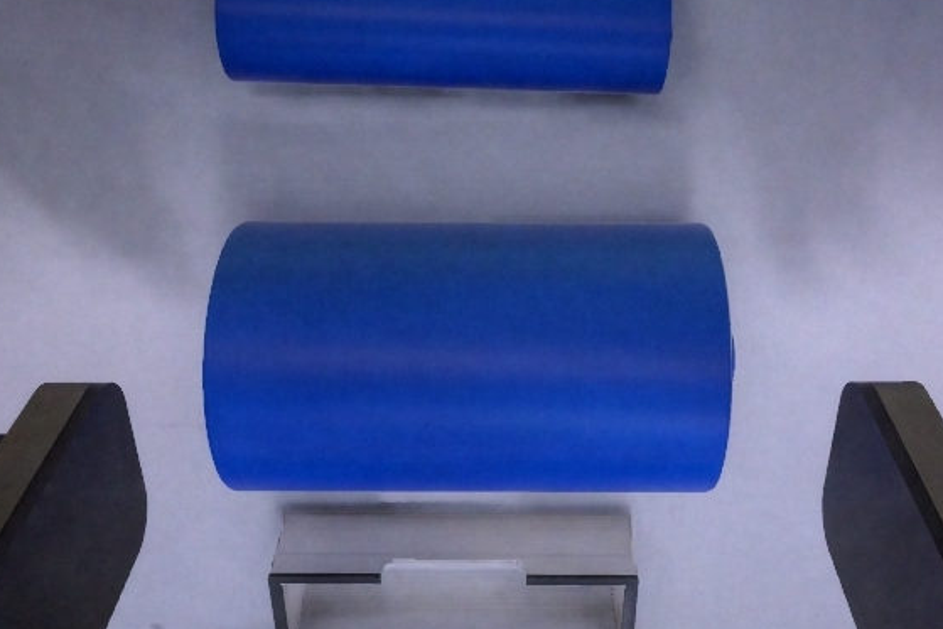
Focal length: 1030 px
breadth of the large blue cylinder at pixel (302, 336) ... 1.2 in
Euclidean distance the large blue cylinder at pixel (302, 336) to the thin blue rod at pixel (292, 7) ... 1.4 in
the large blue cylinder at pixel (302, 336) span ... 2.3 in
